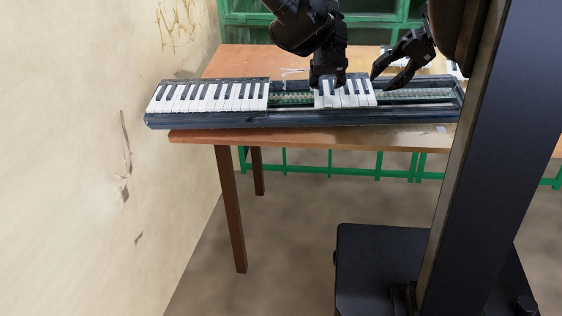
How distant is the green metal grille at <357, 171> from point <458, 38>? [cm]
132.6 cm
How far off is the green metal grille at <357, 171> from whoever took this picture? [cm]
208.6 cm
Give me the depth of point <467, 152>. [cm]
76.8 cm
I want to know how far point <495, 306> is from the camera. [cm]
123.3 cm
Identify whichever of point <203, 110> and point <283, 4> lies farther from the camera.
Point <203, 110>
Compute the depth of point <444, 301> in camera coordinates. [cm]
104.8 cm
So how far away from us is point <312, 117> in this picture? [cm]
116.2 cm
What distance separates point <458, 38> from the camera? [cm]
79.2 cm
